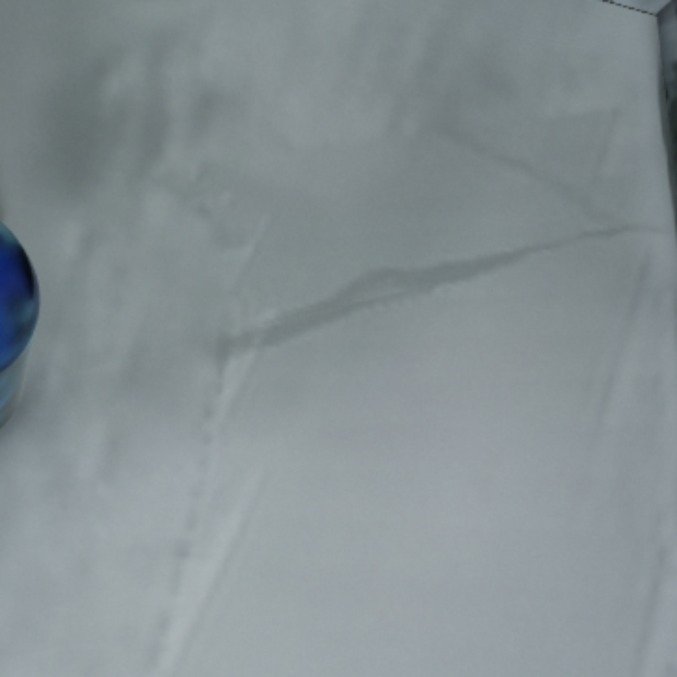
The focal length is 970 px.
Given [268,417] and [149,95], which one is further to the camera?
[149,95]

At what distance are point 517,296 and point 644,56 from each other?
0.834ft

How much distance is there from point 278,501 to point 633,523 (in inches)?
9.75

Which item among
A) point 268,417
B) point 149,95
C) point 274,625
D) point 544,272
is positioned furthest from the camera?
point 544,272

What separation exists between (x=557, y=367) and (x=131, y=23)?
367 mm

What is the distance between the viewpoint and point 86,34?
2.044 feet

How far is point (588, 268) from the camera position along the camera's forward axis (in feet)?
2.33

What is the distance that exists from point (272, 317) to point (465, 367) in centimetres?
13.5

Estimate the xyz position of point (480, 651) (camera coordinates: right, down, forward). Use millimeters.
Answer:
(86, 190, 590)

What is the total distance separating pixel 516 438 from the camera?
2.119 ft

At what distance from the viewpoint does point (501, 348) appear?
2.176 feet

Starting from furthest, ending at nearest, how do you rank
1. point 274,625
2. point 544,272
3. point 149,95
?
point 544,272 → point 149,95 → point 274,625

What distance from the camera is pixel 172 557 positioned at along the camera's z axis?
539 millimetres

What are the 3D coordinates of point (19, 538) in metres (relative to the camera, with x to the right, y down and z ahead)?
(-0.174, 0.109, 0.512)

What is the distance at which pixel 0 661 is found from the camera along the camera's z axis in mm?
490

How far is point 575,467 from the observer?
655 millimetres

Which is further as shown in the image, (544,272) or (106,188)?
(544,272)

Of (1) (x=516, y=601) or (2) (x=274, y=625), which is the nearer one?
(2) (x=274, y=625)

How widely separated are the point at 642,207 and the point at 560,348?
14.4 cm

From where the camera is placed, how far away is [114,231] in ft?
1.93

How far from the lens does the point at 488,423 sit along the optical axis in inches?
25.26

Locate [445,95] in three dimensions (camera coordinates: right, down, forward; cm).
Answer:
(7.6, -17.4, 71.3)

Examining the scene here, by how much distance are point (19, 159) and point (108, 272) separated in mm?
89
